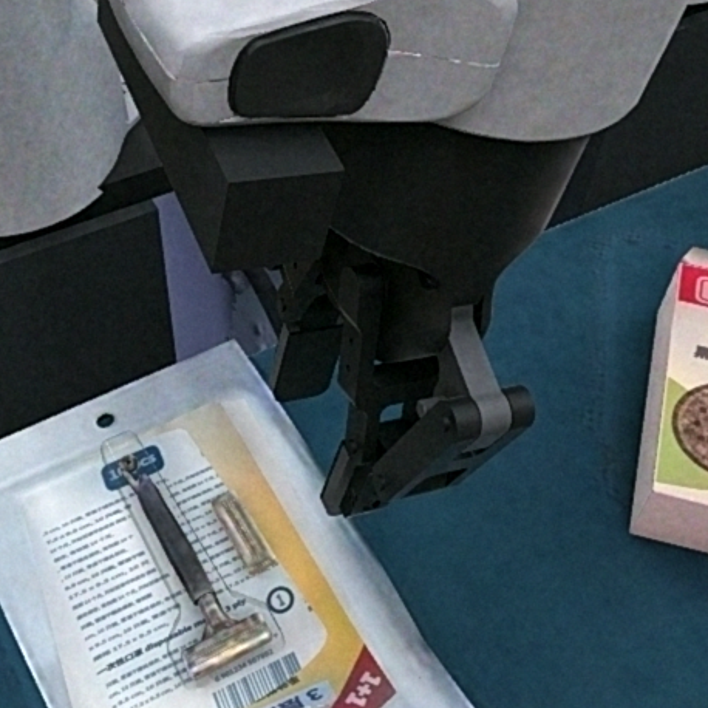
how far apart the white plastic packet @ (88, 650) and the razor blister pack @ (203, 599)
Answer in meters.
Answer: 0.056 m
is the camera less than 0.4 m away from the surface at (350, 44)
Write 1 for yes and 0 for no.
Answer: 1
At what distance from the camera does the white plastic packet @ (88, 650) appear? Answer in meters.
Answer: 0.490 m
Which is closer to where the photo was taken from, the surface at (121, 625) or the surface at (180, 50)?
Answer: The surface at (180, 50)
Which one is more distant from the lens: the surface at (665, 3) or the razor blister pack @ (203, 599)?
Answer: The razor blister pack @ (203, 599)
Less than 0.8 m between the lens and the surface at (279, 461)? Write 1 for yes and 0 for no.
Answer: 1
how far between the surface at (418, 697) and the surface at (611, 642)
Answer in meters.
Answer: 0.098 m
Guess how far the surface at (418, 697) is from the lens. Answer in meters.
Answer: 0.484 m
